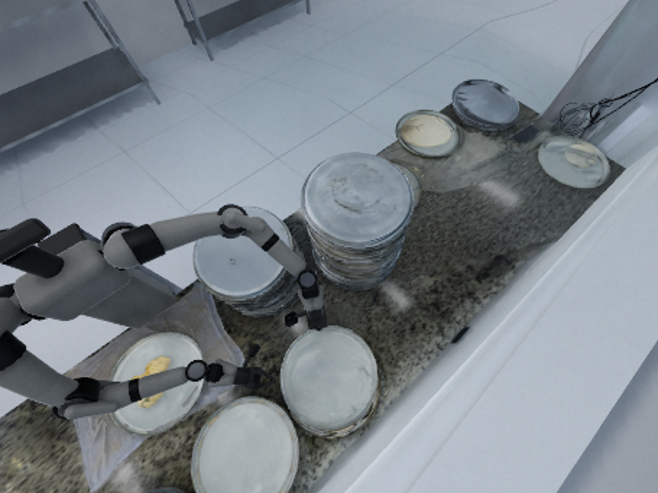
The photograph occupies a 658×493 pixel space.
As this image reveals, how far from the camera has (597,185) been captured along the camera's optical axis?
1348mm

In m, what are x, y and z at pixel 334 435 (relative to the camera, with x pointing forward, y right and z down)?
(0.935, 0.024, 0.648)

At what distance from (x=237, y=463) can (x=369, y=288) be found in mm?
761

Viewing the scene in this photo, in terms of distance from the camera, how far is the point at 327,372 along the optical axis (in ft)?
3.31

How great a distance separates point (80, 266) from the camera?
2.324 ft

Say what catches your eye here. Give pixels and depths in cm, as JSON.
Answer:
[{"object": "empty pan", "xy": [482, 99], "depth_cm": 156.6}]

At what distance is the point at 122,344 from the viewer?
1.12 meters

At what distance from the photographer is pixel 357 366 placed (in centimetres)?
101.8

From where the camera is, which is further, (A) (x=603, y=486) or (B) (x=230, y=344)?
(B) (x=230, y=344)

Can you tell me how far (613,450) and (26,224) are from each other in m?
1.01

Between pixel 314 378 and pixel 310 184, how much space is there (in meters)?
0.68

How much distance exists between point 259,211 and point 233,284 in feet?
0.94

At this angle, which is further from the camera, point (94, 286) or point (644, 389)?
point (94, 286)

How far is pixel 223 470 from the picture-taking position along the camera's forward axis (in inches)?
35.39

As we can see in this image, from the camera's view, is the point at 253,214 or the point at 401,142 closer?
the point at 253,214

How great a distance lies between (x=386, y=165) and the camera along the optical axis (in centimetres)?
94.5

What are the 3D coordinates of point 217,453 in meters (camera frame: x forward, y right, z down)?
(0.920, -0.364, 0.687)

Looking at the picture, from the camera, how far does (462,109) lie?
1.53 meters
